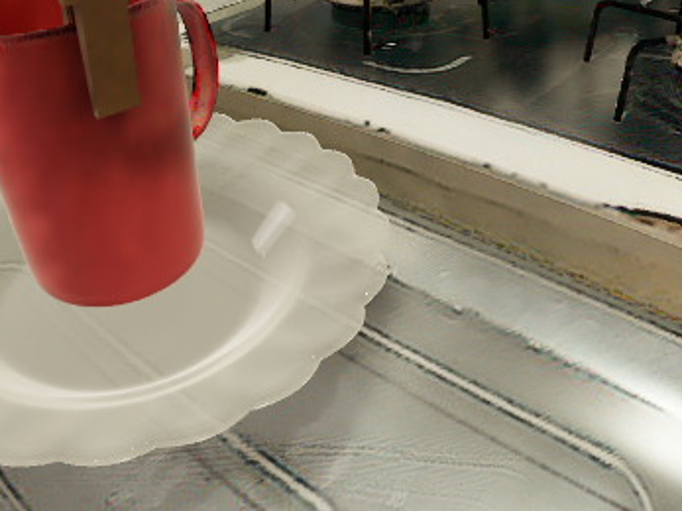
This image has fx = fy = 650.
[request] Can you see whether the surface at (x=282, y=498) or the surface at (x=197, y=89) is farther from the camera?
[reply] The surface at (x=197, y=89)
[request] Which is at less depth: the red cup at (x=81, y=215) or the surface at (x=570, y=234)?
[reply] The red cup at (x=81, y=215)
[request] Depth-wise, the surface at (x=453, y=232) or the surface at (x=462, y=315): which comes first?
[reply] The surface at (x=462, y=315)
